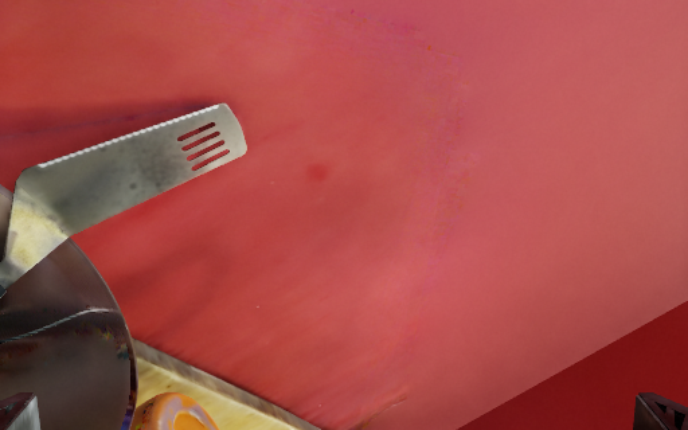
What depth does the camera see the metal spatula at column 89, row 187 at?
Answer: About 0.411 metres
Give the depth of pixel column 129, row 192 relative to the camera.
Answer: About 0.424 metres
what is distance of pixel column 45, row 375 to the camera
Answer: About 0.422 metres
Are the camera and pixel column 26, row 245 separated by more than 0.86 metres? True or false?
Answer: False
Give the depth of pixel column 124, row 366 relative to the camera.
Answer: About 0.408 metres
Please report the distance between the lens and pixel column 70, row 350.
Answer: About 0.423 metres
